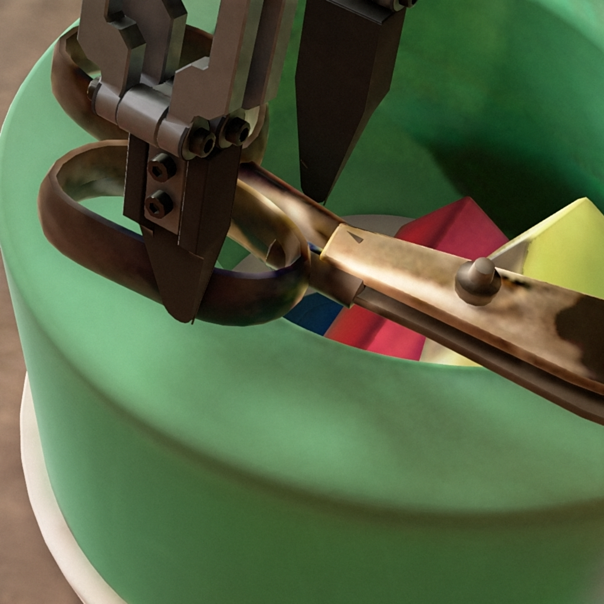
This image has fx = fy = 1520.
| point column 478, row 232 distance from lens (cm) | 52.2 |
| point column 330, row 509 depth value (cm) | 37.4 |
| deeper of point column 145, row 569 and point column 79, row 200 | point column 145, row 569 |
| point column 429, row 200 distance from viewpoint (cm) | 58.1 |
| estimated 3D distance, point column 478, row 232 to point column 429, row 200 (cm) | 6.2 |
